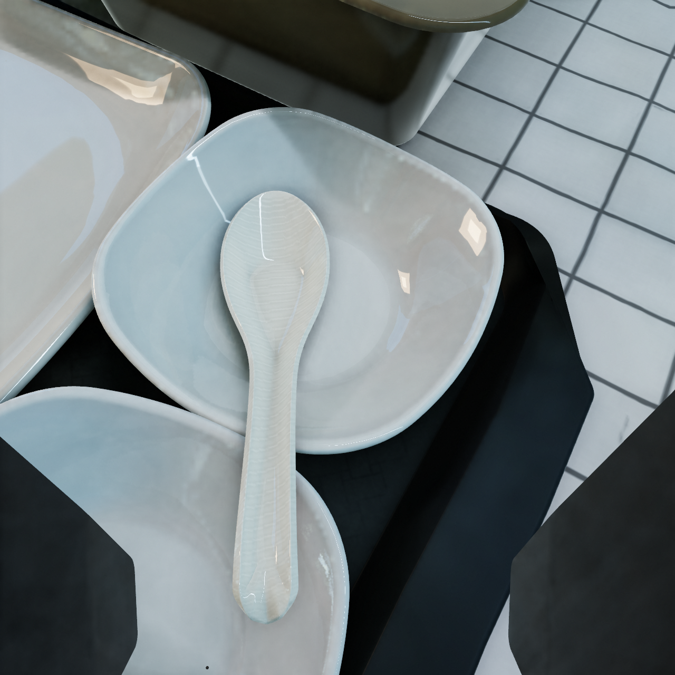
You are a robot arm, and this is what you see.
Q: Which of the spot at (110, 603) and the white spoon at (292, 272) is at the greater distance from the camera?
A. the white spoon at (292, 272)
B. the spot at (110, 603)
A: A. the white spoon at (292, 272)
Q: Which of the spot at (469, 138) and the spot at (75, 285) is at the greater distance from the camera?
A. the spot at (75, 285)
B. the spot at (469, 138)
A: B. the spot at (469, 138)
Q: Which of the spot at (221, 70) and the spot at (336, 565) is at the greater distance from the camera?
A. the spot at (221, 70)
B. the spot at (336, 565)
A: A. the spot at (221, 70)
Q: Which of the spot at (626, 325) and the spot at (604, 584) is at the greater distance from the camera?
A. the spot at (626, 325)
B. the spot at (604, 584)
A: A. the spot at (626, 325)
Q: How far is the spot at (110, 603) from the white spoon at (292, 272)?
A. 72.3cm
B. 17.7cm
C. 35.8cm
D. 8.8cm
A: B. 17.7cm
